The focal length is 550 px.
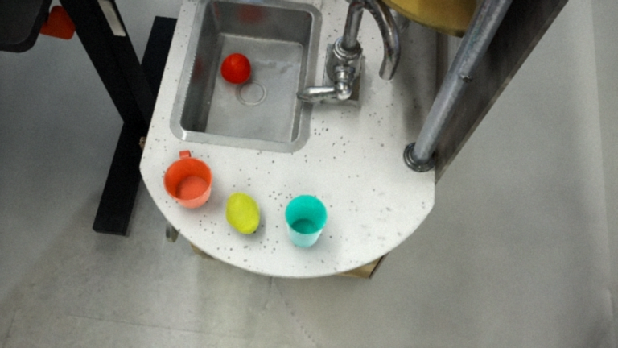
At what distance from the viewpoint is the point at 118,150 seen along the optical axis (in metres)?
1.302

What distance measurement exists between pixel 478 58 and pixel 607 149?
1.087 metres

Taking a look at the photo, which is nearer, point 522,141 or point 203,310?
point 203,310

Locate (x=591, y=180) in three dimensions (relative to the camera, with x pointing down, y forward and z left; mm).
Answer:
(17, 1379, -708)

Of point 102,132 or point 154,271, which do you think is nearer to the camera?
point 154,271

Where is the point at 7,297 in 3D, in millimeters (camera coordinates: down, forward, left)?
(266, 1184, 648)

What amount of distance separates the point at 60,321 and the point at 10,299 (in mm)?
122

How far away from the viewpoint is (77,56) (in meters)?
1.444

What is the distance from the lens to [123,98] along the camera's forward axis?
1.200 meters

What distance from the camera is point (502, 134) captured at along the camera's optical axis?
1.420 m

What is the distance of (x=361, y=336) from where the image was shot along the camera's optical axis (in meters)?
1.193

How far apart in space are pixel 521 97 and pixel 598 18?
1.278 ft

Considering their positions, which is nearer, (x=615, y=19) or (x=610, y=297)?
(x=610, y=297)

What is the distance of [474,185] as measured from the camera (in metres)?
1.355

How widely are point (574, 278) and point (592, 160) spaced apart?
32.2 cm

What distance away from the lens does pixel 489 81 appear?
546 millimetres

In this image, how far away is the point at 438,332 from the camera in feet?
3.954
